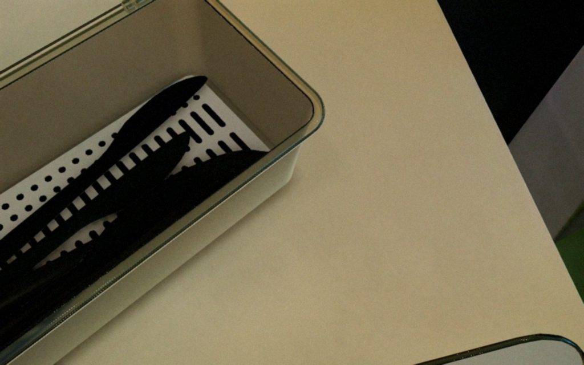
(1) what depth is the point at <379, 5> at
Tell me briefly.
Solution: Roughly 39.1cm from the viewpoint.
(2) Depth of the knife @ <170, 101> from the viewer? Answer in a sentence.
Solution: It's roughly 33.3cm from the lens.
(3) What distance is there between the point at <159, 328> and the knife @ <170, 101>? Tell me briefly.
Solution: Just about 12.2cm.
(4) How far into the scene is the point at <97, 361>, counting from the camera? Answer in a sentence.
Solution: The point at <97, 361> sits about 28.1cm away.
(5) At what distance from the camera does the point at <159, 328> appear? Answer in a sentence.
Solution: The point at <159, 328> sits about 29.0cm away.
